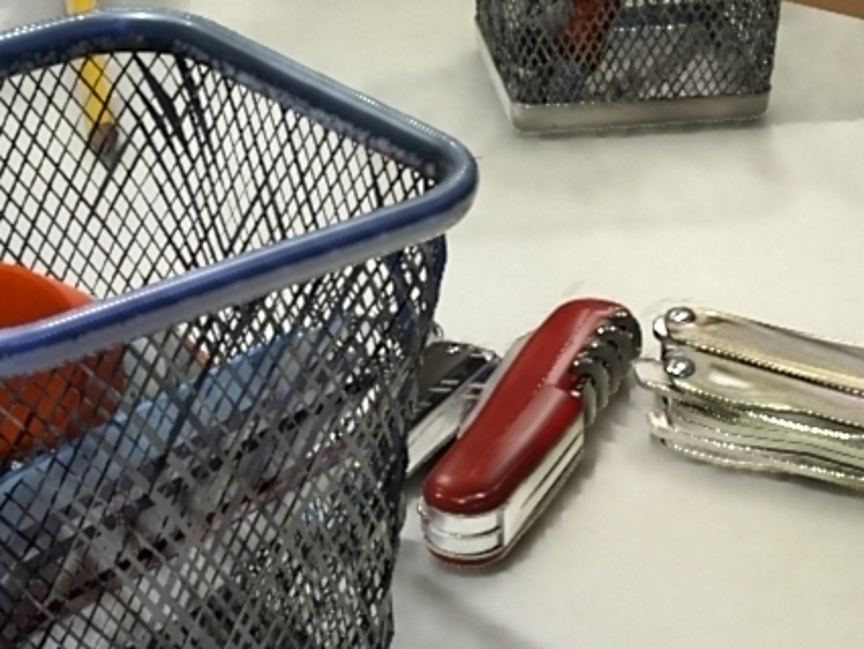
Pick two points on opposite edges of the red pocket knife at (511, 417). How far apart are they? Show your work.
Real span ~ 2.5 cm
Edges: (471, 394), (579, 458)
Span in the image = sqrt((579 - 471)**2 + (458 - 394)**2) = 126 px
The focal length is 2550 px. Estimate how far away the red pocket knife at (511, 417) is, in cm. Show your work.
Distance from the camera = focal length * real span / span in the image = 2550 * 2.5 / 126 = 50.6 cm
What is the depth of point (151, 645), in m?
0.457
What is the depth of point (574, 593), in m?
0.480
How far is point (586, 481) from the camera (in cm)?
51.4
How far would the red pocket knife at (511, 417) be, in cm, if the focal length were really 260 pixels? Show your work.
Distance from the camera = focal length * real span / span in the image = 260 * 2.5 / 126 = 5.2 cm
